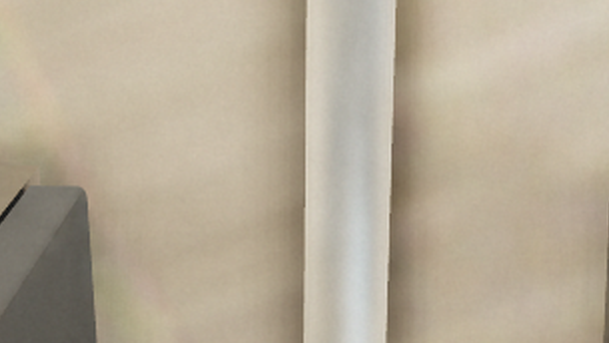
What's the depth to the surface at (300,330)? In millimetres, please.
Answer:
Looks like 89 millimetres.
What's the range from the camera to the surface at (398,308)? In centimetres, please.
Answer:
I'd say 8.8 centimetres.
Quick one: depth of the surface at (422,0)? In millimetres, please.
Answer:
81 millimetres.
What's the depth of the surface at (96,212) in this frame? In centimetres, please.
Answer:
Estimated at 8.7 centimetres.
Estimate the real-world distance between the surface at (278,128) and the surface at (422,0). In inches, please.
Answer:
Estimated: 0.5 inches.
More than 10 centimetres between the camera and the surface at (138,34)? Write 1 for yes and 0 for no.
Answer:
0
